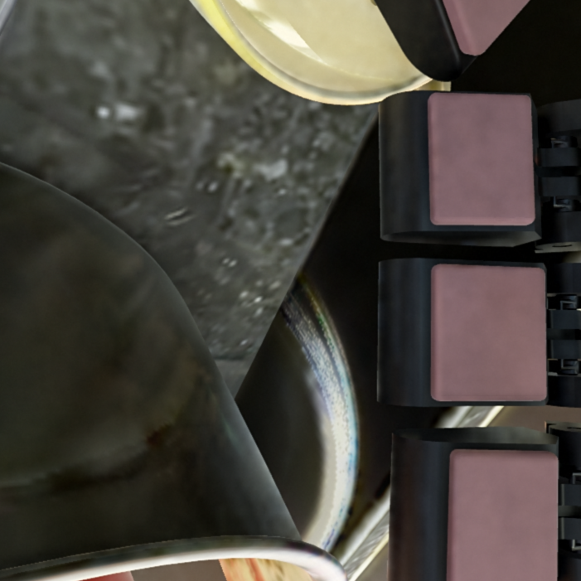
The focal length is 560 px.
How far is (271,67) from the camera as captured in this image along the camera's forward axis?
10.7 cm

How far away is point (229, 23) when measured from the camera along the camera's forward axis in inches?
3.87

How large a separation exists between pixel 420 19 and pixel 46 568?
0.324 feet

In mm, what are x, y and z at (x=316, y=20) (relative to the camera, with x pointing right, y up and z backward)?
(7, 69, -144)

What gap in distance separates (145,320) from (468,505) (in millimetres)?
88

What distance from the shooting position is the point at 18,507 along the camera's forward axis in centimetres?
8.2

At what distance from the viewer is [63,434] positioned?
0.096 metres

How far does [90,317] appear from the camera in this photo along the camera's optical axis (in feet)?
0.409

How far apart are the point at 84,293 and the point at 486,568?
9.7 cm

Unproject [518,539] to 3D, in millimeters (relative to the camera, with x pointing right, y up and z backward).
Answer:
(37, -40, -87)

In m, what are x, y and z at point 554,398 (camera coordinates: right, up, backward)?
(0.052, -0.021, -0.106)

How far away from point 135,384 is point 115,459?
2.2 cm

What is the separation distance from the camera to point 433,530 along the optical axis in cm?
8.9

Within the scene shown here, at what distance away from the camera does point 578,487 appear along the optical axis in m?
0.097

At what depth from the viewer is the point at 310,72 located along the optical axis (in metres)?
0.122

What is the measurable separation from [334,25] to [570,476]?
4.62 inches

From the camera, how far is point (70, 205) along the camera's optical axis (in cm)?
15.8

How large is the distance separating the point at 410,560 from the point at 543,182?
2.88 inches
